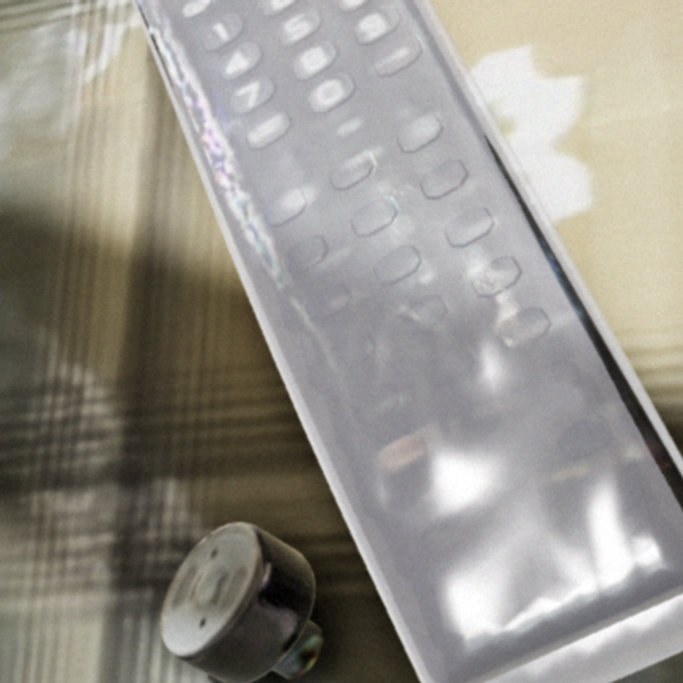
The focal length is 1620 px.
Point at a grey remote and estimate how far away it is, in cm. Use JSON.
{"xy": [624, 564], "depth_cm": 24.5}
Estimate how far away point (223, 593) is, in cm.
27.2
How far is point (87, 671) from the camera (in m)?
0.299
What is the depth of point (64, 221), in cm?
34.0
